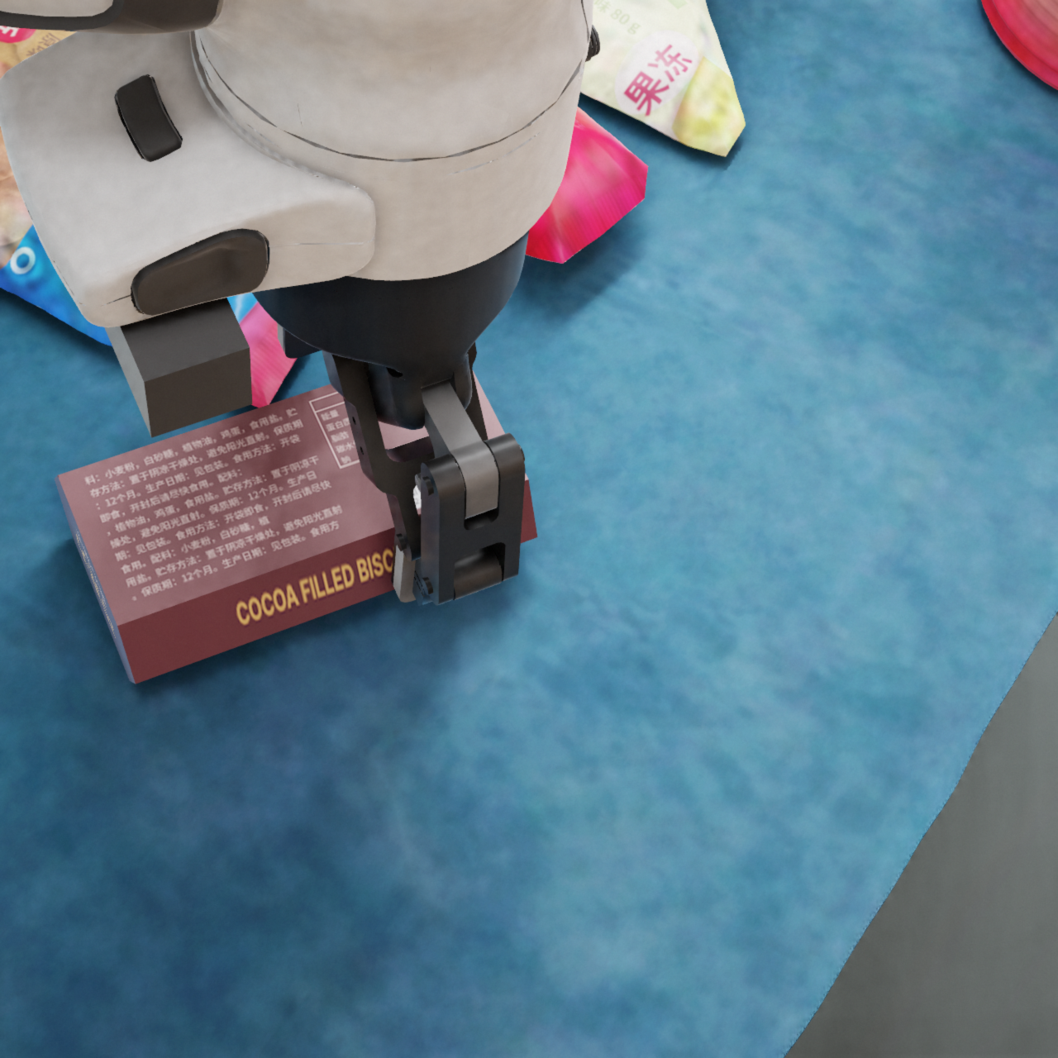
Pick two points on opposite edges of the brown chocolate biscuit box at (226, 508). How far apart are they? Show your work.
Physical span ≈ 6.6 cm
Endpoints: (197, 428), (272, 633)
Span in the image = √((272 − 197)² + (633 − 428)²) = 218 px
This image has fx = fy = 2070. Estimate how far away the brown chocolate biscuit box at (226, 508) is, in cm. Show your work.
Depth = focal length × physical span / span in the image = 2070 × 6.6 / 218 = 62.7 cm
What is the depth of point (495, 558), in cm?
56.6
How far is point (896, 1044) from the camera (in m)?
1.358
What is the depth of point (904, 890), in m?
1.409
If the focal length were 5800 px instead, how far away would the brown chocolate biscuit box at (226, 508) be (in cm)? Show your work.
Depth = focal length × physical span / span in the image = 5800 × 6.6 / 218 = 175.6 cm
